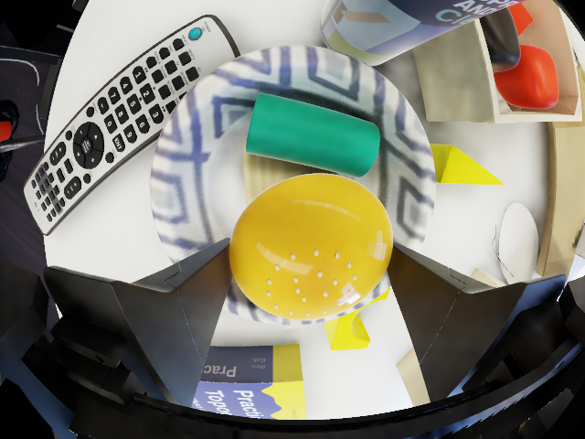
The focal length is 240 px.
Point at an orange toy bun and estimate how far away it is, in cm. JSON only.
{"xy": [301, 240], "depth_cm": 8.3}
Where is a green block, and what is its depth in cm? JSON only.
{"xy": [297, 122], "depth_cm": 9.8}
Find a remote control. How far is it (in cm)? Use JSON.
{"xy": [97, 142], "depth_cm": 10.5}
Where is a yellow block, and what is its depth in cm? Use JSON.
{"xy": [450, 164], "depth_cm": 11.6}
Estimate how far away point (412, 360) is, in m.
0.202
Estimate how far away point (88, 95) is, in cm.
11.2
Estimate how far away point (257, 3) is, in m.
0.103
